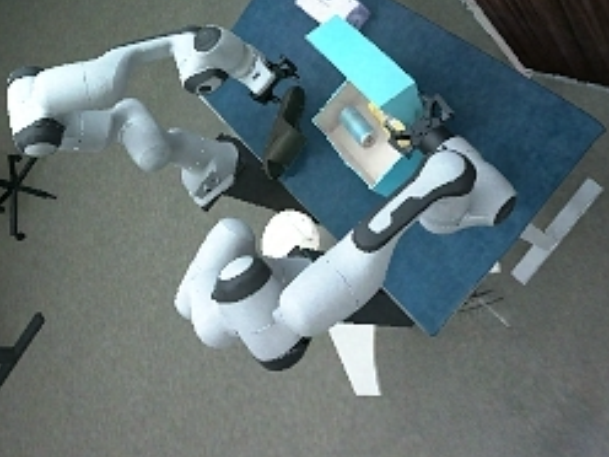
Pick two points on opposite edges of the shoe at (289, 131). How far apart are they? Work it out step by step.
Actual size ≈ 27.6 cm
Edge pixels: (273, 178), (304, 94)
Size in pixels = √((304 − 273)² + (178 − 94)²) = 90 px
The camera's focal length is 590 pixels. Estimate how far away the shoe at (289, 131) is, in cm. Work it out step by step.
Distance = focal length × actual size ÷ size in pixels = 590 × 27.6 ÷ 90 = 180.9 cm
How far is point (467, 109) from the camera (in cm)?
148.7
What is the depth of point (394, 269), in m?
1.49
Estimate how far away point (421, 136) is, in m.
1.25
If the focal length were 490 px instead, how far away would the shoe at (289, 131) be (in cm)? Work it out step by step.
Distance = focal length × actual size ÷ size in pixels = 490 × 27.6 ÷ 90 = 150.3 cm
